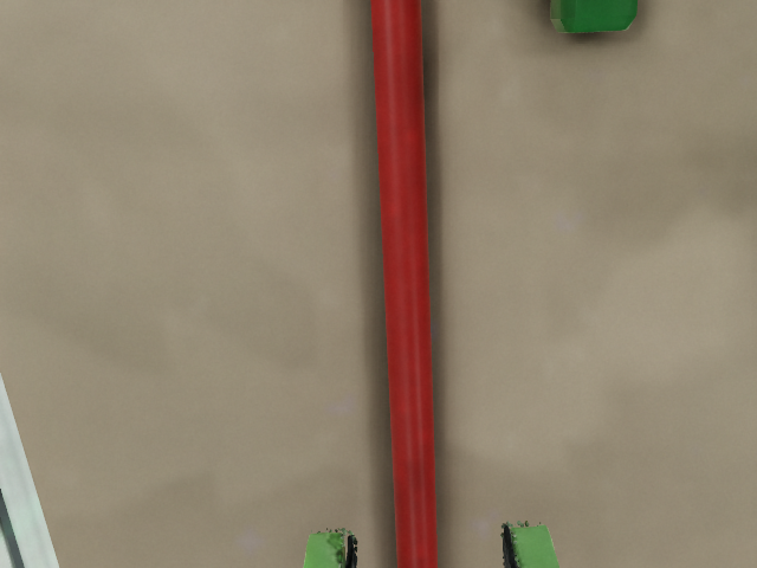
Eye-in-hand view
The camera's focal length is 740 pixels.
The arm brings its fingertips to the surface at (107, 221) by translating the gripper 0.080 m to the left, 0.060 m up and 0.055 m forward.
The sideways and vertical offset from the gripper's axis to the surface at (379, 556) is 0.012 m to the left and 0.036 m down.
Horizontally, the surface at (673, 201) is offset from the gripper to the right.
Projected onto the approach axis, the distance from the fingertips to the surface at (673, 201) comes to 0.055 m.
